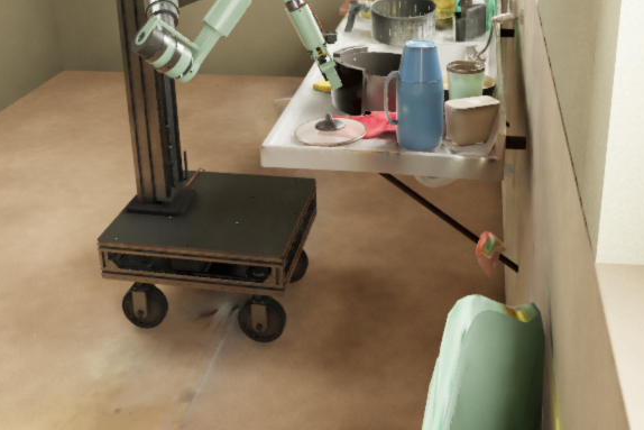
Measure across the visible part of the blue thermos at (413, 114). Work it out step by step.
Physical size: about 16.0 cm
Opposite edges: (412, 150), (414, 81)
Apparent size = sqrt((414 - 412)^2 + (150 - 81)^2) = 69 px
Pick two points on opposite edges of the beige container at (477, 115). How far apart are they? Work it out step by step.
Physical size: about 10.9 cm
Opposite edges: (471, 97), (475, 144)
Apparent size = sqrt((475 - 471)^2 + (144 - 97)^2) = 47 px
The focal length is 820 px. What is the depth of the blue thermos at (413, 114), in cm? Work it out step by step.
Depth = focal length * physical size / apparent size = 820 * 16.0 / 69 = 190.1 cm
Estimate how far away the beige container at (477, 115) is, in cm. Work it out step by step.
Depth = focal length * physical size / apparent size = 820 * 10.9 / 47 = 190.2 cm
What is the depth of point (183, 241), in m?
2.465
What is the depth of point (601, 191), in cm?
79.3
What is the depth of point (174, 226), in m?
2.562
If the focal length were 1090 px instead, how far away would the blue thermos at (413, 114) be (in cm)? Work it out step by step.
Depth = focal length * physical size / apparent size = 1090 * 16.0 / 69 = 252.8 cm
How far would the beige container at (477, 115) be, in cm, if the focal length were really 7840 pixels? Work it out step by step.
Depth = focal length * physical size / apparent size = 7840 * 10.9 / 47 = 1818.2 cm
